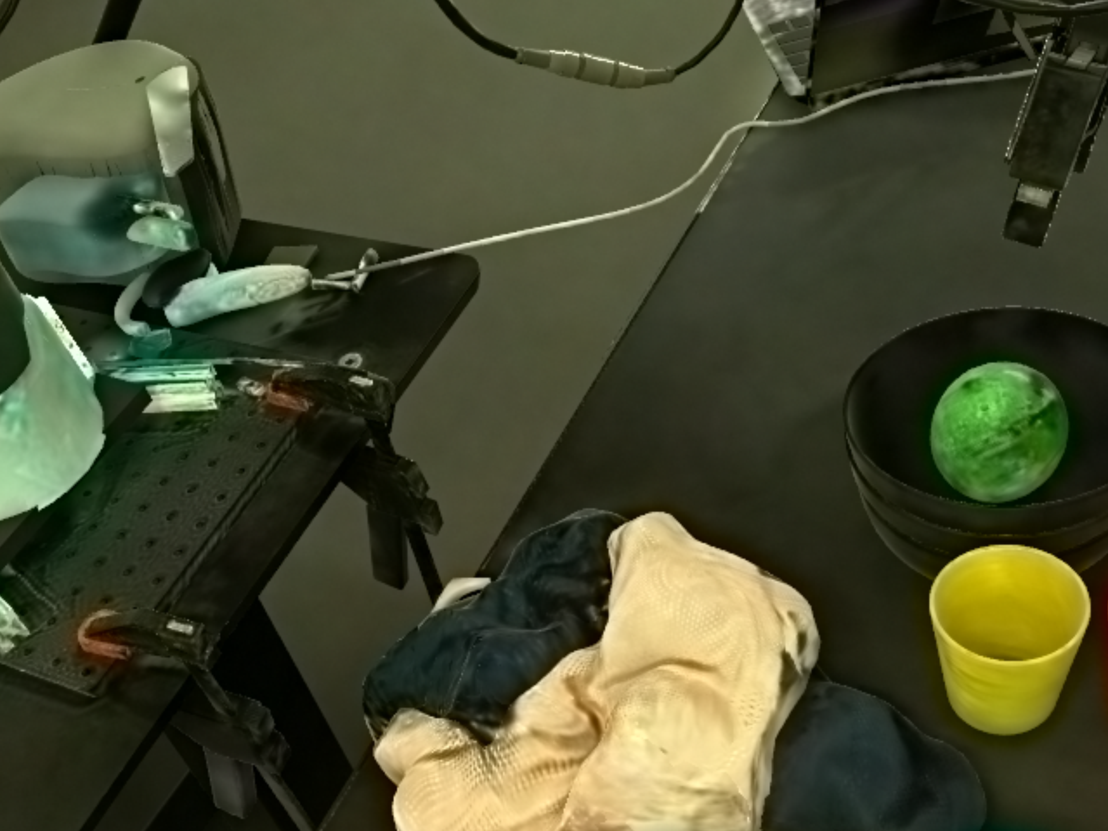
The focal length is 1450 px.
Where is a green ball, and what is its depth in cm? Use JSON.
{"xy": [1006, 453], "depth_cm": 78.2}
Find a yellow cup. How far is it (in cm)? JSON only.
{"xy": [1011, 639], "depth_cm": 80.1}
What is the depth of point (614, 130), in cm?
250.3
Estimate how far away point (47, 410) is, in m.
0.941
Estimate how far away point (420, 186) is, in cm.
251.8
